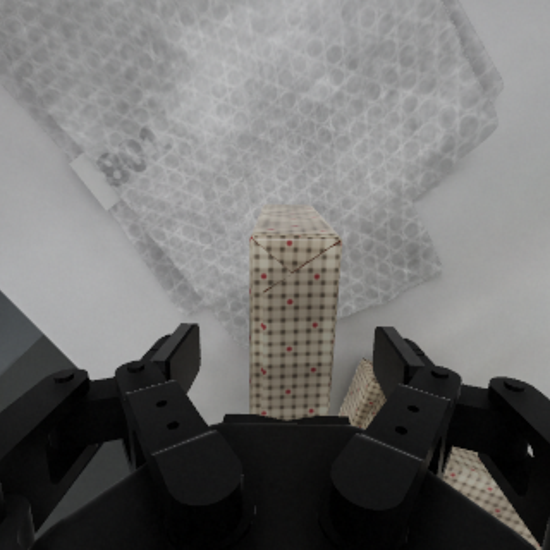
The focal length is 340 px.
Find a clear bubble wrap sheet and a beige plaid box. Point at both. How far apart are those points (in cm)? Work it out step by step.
Clear bubble wrap sheet: pixel (191, 303), depth: about 23.0 cm
Beige plaid box: pixel (279, 301), depth: about 11.7 cm
Gap in the image plane: about 6.0 cm
Depth gap = 23.0 - 11.7 = 11.3 cm
Total distance = sqrt(gap in the image plane^2 + depth gap^2) = sqrt(6.0^2 + 11.3^2) = 12.8 cm
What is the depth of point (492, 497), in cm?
15.6
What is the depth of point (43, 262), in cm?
23.4
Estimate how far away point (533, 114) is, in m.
0.204
